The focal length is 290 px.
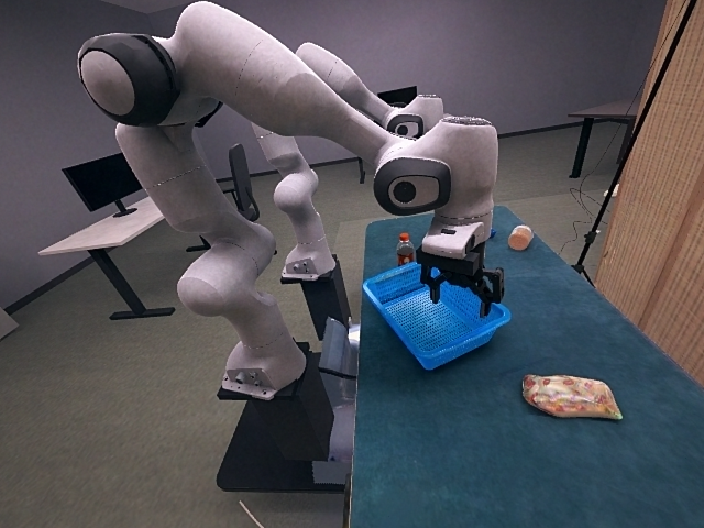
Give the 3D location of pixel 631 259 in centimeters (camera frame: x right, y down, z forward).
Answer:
(142.0, -2.5, 146.3)

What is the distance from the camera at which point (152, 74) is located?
0.352 meters

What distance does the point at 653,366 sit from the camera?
629mm

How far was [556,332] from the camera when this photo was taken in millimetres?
745

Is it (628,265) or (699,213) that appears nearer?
(699,213)

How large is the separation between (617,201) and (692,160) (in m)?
0.490

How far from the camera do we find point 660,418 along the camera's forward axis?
1.785ft

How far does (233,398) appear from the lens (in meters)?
0.734

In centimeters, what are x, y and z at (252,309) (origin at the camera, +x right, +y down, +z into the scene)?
(-20.6, 9.4, 59.6)

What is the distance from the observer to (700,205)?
3.491 feet

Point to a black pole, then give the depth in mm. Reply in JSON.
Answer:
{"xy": [684, 22], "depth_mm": 1060}

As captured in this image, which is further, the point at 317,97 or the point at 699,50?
the point at 699,50

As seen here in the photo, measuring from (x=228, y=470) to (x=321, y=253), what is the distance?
92.0 centimetres

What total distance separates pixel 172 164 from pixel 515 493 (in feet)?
2.589

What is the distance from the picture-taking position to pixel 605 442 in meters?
0.526

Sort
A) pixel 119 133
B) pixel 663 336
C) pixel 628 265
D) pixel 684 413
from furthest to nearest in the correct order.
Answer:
pixel 628 265, pixel 663 336, pixel 684 413, pixel 119 133

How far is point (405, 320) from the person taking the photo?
0.867 meters

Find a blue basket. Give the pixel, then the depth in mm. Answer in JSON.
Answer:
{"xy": [484, 331], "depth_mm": 655}

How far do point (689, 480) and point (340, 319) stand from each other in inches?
38.98
